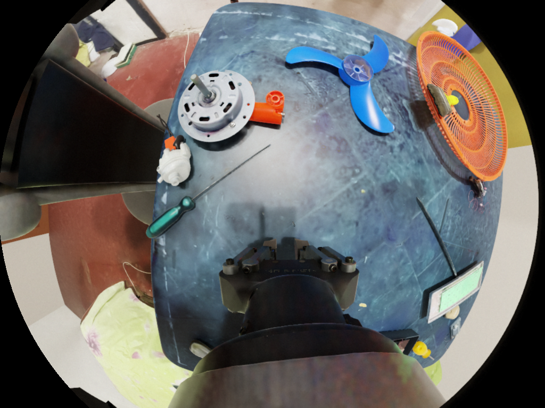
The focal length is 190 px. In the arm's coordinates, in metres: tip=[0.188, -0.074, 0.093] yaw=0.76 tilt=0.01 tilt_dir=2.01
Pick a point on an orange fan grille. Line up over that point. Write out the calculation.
Orange fan grille: at (429, 64)
Going straight down, the gripper lands at: (284, 236)
Offset right in the picture ≈ 0.295 m
Offset up in the picture ≈ 0.317 m
Picture right, in the arm's axes = (cos(yaw), sin(yaw)) = (cos(0.76), sin(0.76)) = (0.725, 0.689)
Picture up, in the arm's axes = (-sin(yaw), cos(yaw)) = (-0.689, 0.725)
Move = offset right × picture right + offset up × picture up = 0.295 × (0.725, 0.689) + 0.317 × (-0.689, 0.725) = (-0.005, 0.433) m
Target = tip + move = (0.188, -0.074) + (-0.005, 0.433) = (0.183, 0.359) m
Distance to move = √((-0.005)² + 0.433²) = 0.433 m
Lined up already (within 0.02 m)? 0.433 ≥ 0.02, so no
